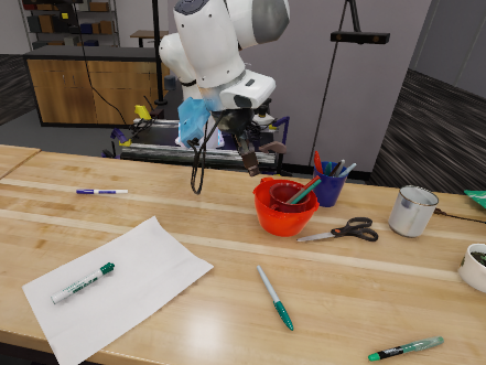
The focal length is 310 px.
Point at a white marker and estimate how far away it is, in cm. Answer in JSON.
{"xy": [76, 287], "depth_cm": 56.4}
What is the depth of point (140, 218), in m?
0.757
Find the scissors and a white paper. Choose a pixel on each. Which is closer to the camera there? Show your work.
Scissors: pixel (344, 231), depth ≈ 70.5 cm
White paper: pixel (99, 312), depth ≈ 53.7 cm
Depths: 53.7 < 70.5
Closer: white paper
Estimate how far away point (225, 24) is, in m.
0.472
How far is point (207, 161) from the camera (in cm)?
112.8
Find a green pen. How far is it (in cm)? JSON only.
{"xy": [400, 350], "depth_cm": 47.8}
